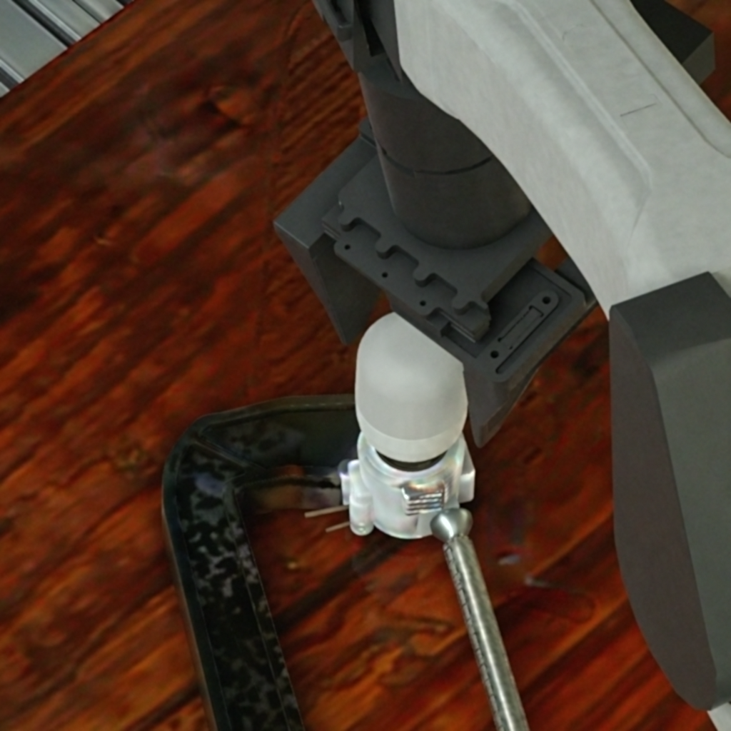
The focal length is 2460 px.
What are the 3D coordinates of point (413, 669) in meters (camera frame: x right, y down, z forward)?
(0.021, 0.132, 1.067)

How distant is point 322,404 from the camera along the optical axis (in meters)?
1.115

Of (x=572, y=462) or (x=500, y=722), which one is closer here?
(x=500, y=722)

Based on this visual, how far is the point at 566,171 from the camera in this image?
0.707 m

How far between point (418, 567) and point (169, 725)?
13.3 cm

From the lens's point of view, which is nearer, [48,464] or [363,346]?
[363,346]

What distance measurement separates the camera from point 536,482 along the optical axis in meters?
1.122

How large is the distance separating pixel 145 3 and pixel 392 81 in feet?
1.548

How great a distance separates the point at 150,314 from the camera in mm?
1181

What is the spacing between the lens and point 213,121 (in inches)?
49.25

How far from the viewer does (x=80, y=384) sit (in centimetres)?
115.8

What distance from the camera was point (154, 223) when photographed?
1.214 m

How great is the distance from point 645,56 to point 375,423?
334mm

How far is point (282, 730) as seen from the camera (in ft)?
3.378

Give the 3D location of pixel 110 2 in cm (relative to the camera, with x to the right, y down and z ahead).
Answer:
(-13.5, -19.2, 130.1)

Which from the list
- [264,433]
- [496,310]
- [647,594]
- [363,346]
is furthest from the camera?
[264,433]

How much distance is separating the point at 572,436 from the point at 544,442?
0.045ft
